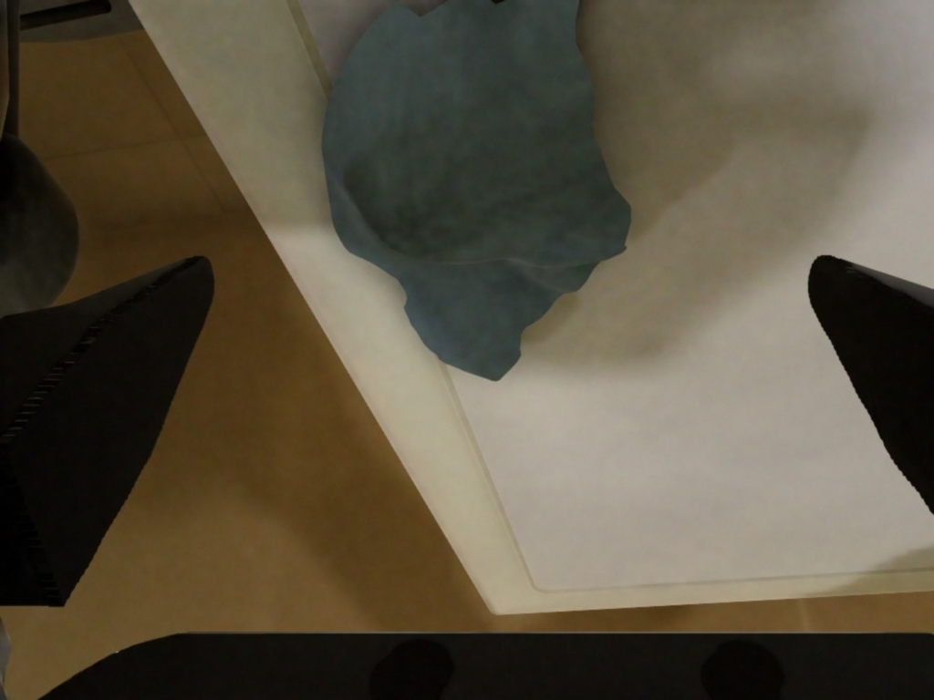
Reaching the cloth at (489, 171) means the fingers travel 0.1 inches to the left, 0.4 inches up and 0.3 inches forward.
The gripper's remaining advance to be level with the spot at pixel (14, 255) is 7.9 inches.
The image puts the spot at pixel (530, 36) at a depth of 5.5 inches.
With respect to the gripper tips, the lateral displacement of the spot at pixel (14, 255) is 8.3 inches to the left.
